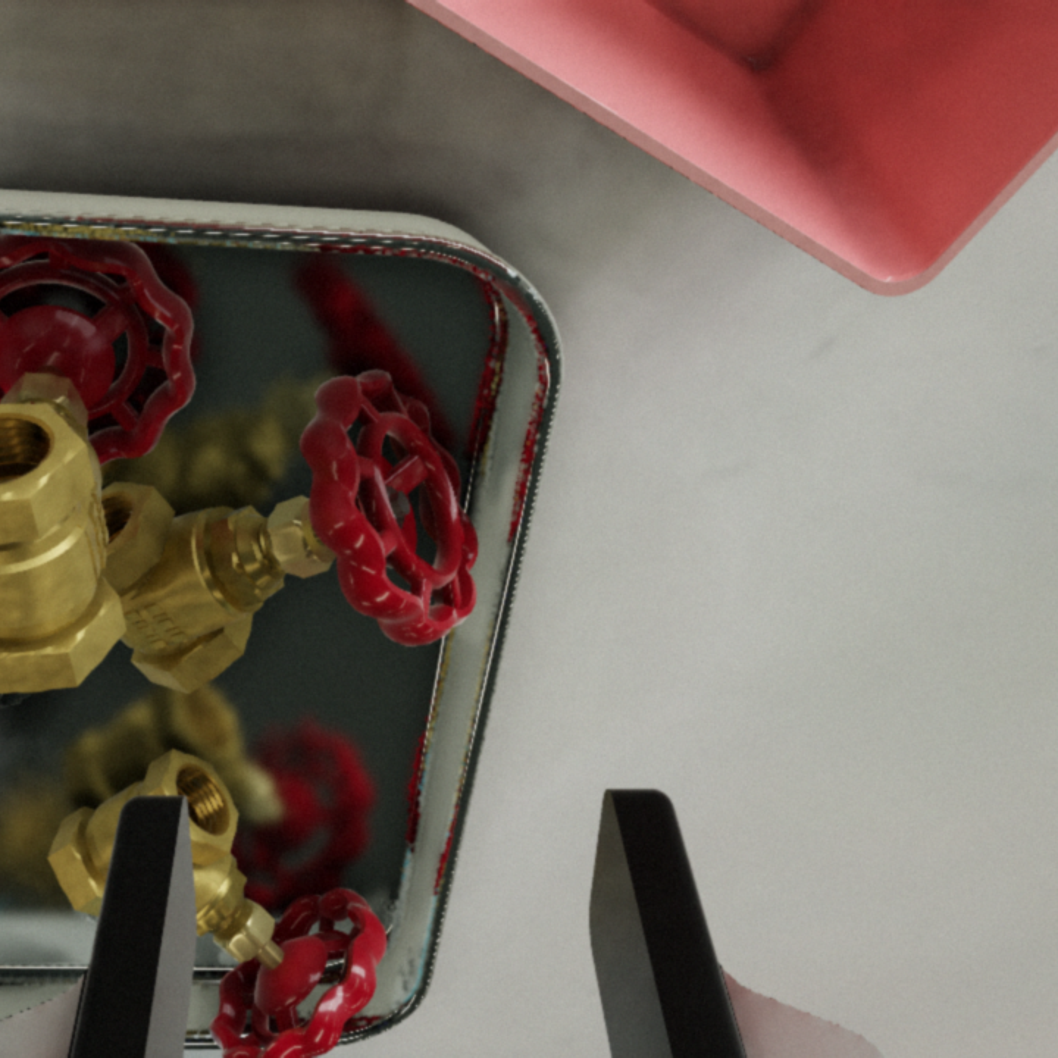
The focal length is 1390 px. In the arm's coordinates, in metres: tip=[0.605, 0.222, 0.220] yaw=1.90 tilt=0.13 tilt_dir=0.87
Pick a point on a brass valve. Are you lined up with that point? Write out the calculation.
Brass valve: at (30, 481)
Spot straight below the gripper: (328, 275)
Offset right in the picture ~ -0.043 m
Offset up in the picture ~ 0.007 m (measured parallel to the ground, though from here the point appears below the landing spot)
Picture right, in the arm's axes = (cos(yaw), sin(yaw)) = (cos(1.90), sin(1.90)) = (-0.323, 0.946)
Picture up, in the arm's axes = (-sin(yaw), cos(yaw)) = (-0.946, -0.323)
Move = offset right * picture right + offset up * picture up = -0.043 * (-0.323, 0.946) + 0.007 * (-0.946, -0.323) = (0.007, -0.043) m
Goal = tip + move = (0.605, 0.222) + (0.007, -0.043) = (0.612, 0.179) m
Distance to move = sqrt(0.007**2 + (-0.043)**2) = 0.044 m
Lined up (within 0.02 m)? 0.044 >= 0.02, so no
